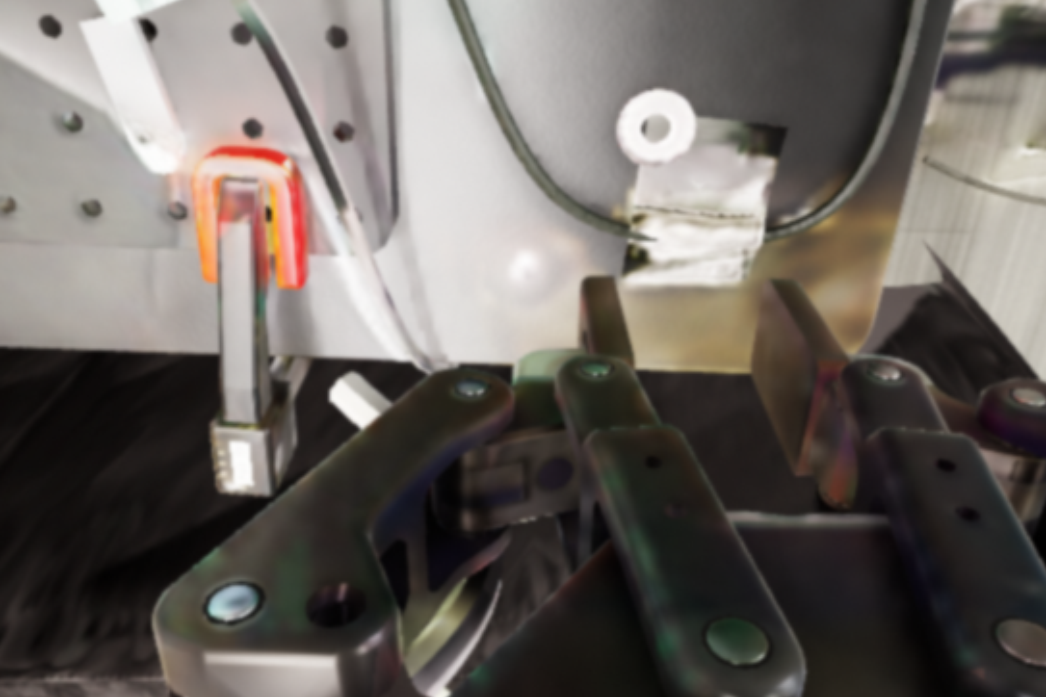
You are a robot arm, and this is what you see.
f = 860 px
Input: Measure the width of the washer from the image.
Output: Around 2.2 centimeters.
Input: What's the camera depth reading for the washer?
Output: Around 24.9 centimeters.
